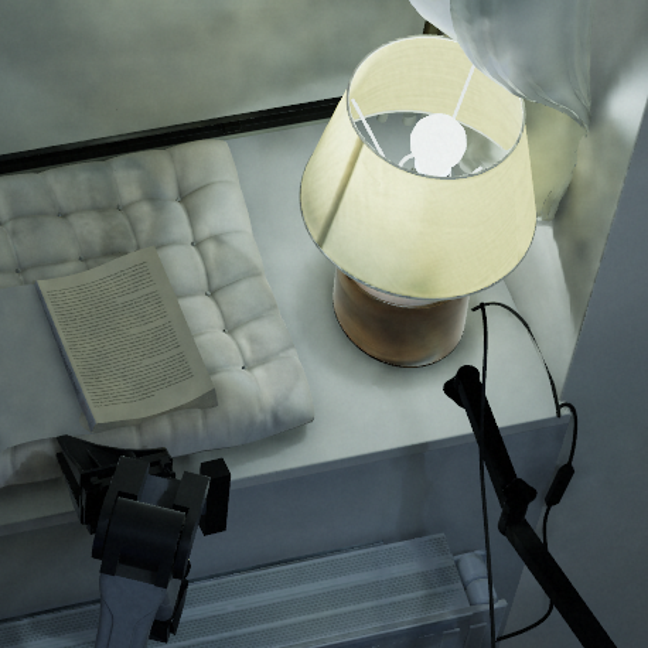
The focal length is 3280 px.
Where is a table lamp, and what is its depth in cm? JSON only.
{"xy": [413, 232], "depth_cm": 347.6}
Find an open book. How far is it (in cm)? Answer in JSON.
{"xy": [129, 320], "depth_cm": 362.2}
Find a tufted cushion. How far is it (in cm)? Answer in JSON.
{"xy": [210, 286], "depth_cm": 369.8}
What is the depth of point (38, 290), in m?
3.639
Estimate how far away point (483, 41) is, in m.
3.314
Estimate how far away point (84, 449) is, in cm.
349.1
